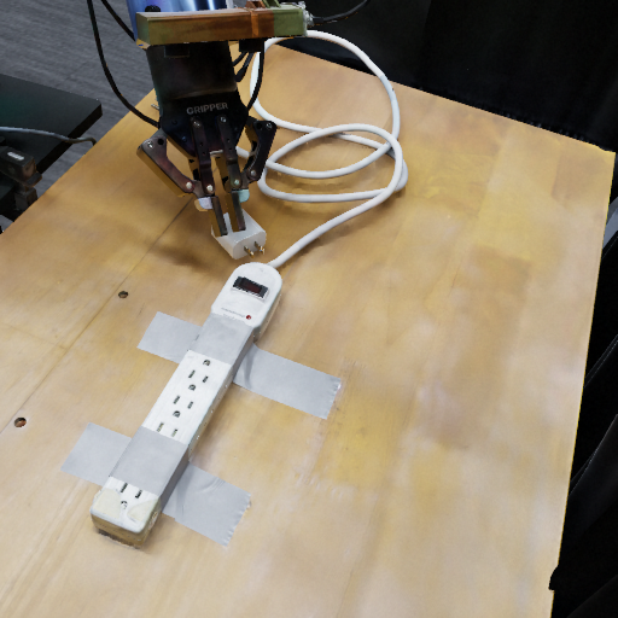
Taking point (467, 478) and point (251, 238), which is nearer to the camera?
point (467, 478)

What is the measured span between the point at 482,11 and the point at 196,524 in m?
0.734

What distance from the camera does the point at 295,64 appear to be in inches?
38.28

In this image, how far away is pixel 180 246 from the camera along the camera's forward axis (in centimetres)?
71.5

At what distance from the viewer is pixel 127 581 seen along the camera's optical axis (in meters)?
0.494

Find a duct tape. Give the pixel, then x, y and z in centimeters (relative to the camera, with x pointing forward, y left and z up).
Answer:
[150, 468], at (52.2, 12.2, -12.3)

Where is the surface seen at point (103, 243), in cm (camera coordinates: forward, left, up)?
(70.6, 21.4, 6.8)

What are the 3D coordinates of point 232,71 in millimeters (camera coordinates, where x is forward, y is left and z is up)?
(612, 69, 213)

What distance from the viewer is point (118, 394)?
59.3 cm

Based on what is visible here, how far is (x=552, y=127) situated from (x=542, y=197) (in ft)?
0.610

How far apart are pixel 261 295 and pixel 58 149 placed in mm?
333

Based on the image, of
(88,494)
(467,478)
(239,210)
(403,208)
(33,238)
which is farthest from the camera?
(403,208)

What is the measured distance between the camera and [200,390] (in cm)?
57.3

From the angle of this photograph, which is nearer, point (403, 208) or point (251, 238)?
point (251, 238)

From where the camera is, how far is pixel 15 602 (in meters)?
0.476

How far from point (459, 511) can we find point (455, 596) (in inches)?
2.74

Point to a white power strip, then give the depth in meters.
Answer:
(192,410), 0.559 meters

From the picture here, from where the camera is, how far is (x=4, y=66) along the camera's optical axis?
216.9cm

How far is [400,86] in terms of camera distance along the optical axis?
96.9cm

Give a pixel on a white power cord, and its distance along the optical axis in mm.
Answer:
(336,133), 855 mm
